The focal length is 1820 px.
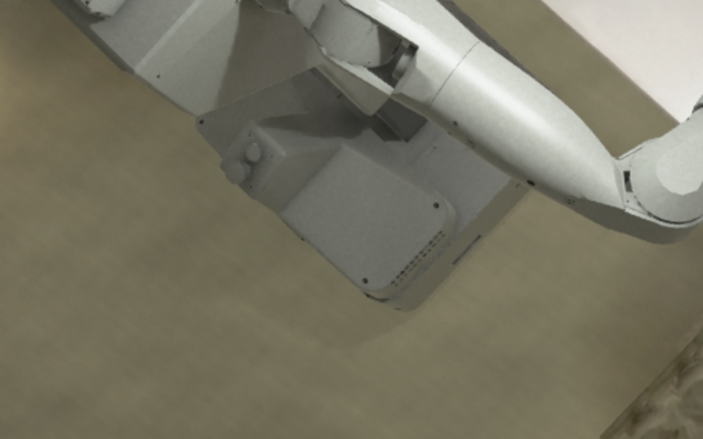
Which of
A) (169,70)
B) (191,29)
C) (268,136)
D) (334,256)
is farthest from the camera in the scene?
(334,256)

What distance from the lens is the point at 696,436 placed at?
10.666 feet

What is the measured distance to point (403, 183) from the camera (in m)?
3.14

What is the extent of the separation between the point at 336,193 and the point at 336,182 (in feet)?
0.06

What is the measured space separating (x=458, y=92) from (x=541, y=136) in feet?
0.36

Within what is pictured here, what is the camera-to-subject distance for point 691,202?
2.13 meters

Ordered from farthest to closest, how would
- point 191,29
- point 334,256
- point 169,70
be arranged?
1. point 334,256
2. point 169,70
3. point 191,29

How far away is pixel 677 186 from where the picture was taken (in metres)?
2.12

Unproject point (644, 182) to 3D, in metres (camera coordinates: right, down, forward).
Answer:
(0.345, -0.044, 2.130)

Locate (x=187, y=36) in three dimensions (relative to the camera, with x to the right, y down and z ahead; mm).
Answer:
(-188, -210, 2086)

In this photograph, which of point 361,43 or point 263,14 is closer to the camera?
point 361,43

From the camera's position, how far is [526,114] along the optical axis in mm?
2128

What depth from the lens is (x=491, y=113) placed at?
2131 millimetres

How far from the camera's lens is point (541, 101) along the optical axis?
2140 millimetres

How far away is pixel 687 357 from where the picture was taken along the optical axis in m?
3.28

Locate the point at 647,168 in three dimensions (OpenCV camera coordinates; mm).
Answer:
(348, -60, 2133)

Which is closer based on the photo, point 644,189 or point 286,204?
point 644,189

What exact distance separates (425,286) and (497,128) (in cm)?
126.3

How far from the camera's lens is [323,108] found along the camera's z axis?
125.04 inches

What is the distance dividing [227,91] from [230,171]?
0.54m

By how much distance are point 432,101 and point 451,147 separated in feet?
3.76

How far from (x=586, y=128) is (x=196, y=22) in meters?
0.48

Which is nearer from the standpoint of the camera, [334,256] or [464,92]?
[464,92]
